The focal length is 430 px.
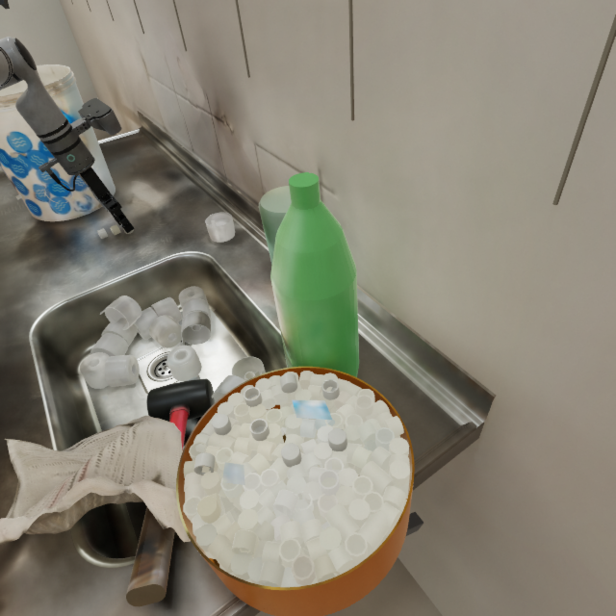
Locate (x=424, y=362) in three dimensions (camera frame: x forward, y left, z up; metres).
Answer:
(0.587, -0.158, -0.073)

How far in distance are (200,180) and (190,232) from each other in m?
0.221

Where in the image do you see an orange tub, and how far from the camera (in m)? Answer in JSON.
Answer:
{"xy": [332, 600], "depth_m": 0.370}

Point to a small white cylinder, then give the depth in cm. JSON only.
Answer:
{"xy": [245, 541], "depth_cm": 35.8}

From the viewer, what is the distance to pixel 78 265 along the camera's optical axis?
0.862m

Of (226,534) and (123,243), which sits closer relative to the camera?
(226,534)

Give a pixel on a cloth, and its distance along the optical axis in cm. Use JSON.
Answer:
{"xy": [58, 504], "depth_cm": 41.1}

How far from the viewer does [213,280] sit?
0.870m

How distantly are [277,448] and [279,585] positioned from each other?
0.124 m

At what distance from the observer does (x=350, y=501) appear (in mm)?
388

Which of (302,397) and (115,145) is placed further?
(115,145)

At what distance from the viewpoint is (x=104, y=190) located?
839mm

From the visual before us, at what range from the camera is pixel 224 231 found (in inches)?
33.71

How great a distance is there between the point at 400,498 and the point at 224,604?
0.205 m

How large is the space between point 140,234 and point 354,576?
2.593 ft

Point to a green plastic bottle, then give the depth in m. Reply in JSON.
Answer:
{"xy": [320, 245], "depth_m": 0.415}

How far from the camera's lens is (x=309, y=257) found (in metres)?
0.417

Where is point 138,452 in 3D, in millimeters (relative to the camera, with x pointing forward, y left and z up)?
(508, 198, -169)

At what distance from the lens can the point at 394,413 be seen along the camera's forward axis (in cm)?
45.3

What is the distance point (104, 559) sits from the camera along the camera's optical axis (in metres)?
0.461

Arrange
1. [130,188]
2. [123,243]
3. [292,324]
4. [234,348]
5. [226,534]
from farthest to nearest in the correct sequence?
1. [130,188]
2. [123,243]
3. [234,348]
4. [292,324]
5. [226,534]
